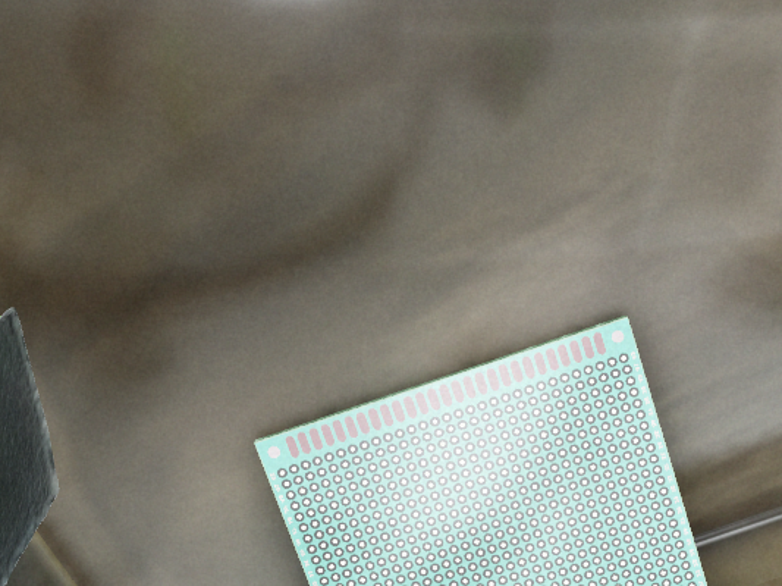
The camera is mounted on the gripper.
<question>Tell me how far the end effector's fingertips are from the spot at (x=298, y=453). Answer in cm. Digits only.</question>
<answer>8.2</answer>
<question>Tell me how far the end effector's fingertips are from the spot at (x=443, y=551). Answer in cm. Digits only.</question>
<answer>9.2</answer>
